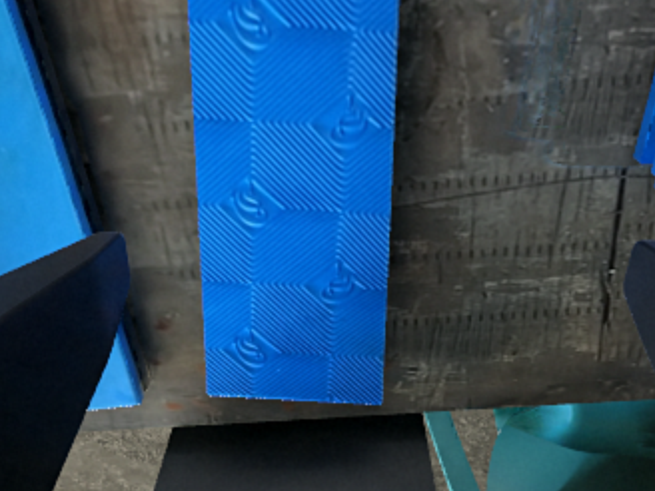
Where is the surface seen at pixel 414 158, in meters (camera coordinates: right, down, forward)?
(0.036, -0.036, 0.265)

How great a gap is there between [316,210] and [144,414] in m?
0.156

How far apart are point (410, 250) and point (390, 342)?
0.165ft

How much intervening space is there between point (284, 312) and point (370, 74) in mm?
105

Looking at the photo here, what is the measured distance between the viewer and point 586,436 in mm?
533

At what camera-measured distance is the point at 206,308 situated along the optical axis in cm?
27.1

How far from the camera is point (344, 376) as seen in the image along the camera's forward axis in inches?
11.33

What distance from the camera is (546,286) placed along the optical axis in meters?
0.294

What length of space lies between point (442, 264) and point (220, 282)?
0.098 meters

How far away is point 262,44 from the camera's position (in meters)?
0.220

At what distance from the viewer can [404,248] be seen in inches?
11.22

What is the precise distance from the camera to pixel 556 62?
246mm

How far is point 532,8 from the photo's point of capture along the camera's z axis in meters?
0.237

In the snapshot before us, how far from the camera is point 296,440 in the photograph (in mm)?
351

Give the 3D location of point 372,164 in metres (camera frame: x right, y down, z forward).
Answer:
(0.017, -0.030, 0.240)

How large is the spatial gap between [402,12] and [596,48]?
2.95 inches

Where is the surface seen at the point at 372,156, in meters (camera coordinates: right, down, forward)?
(0.017, -0.033, 0.239)
